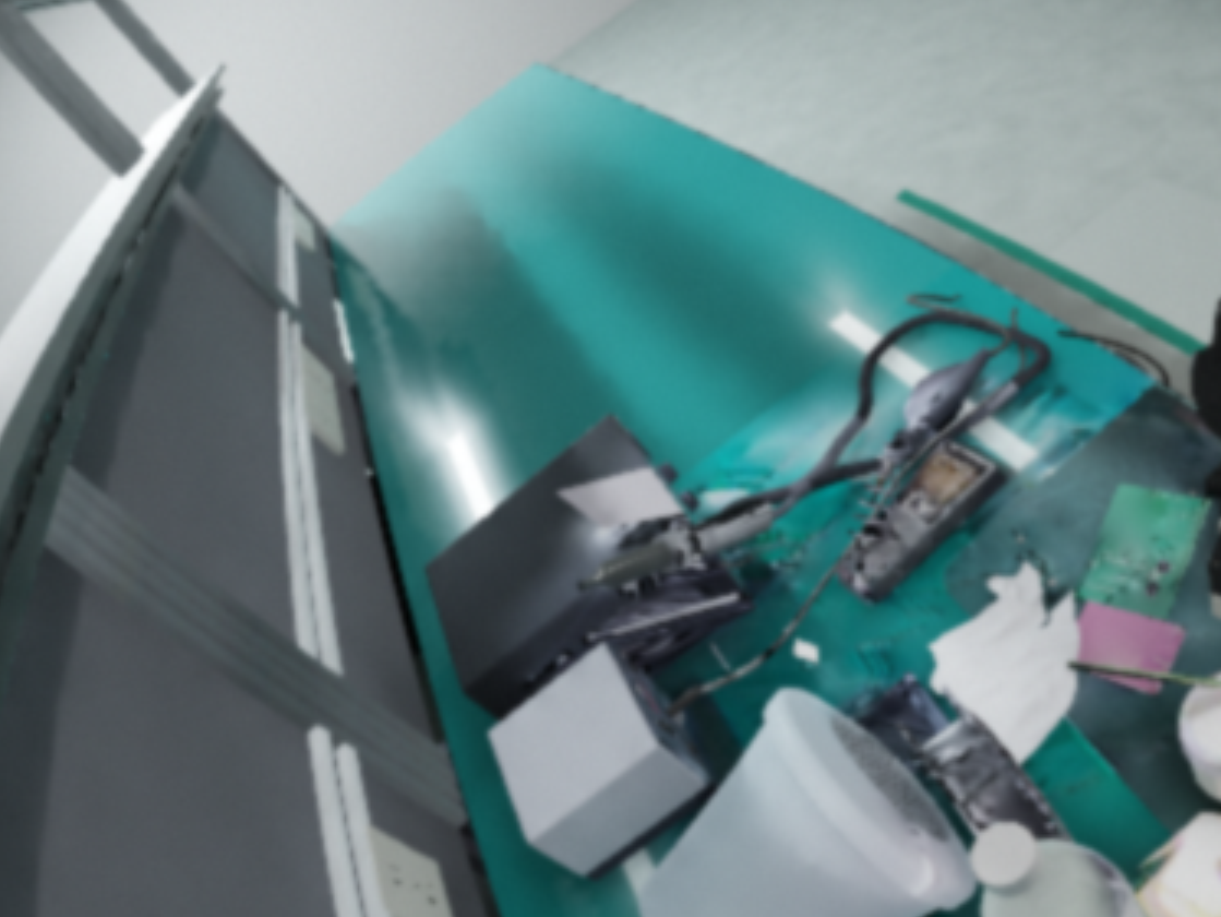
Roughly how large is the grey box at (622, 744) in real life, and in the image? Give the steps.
True size: about 16.8 cm
Opposite edges: (518, 821), (692, 694)
Size in pixels = sqrt((692 - 518)^2 + (821 - 694)^2) = 215 px
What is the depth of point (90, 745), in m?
0.489
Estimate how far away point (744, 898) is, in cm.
53.2
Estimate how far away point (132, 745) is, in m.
0.526
